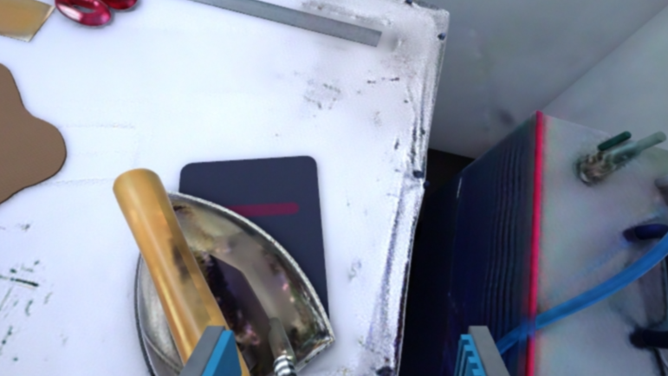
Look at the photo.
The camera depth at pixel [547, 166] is 38.4 centimetres.
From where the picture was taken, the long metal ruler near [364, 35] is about 44.6 centimetres away.
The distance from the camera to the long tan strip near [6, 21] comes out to 41.2 centimetres.
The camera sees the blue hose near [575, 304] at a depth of 29.8 centimetres.
